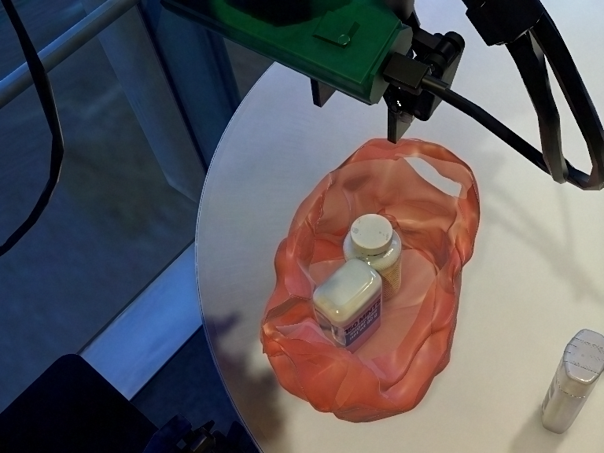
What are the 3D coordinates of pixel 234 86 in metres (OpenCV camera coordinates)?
(-0.155, -0.324, 1.631)

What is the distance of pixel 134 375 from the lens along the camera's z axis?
1.899m

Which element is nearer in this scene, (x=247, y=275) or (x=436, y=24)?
(x=247, y=275)

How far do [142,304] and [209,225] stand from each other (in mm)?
1285

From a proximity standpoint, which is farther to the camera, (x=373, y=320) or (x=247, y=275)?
(x=247, y=275)

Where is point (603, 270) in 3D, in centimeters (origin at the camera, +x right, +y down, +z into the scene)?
(30.6, 4.5, 71.8)

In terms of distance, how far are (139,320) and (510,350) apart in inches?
58.15

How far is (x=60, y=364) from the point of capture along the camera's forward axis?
747 millimetres

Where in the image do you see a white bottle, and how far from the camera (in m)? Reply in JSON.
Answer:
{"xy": [565, 403], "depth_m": 0.572}

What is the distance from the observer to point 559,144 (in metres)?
0.204

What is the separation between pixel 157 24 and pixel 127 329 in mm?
866

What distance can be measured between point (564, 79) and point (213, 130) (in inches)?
63.73

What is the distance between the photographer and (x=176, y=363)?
1914 millimetres

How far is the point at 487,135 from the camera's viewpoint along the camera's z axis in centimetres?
83.7

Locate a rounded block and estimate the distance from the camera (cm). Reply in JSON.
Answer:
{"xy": [352, 317], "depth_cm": 62.3}

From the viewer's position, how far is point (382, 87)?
0.336 meters

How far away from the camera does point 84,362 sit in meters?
0.745

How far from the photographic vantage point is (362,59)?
0.323 m

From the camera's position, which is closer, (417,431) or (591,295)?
(417,431)
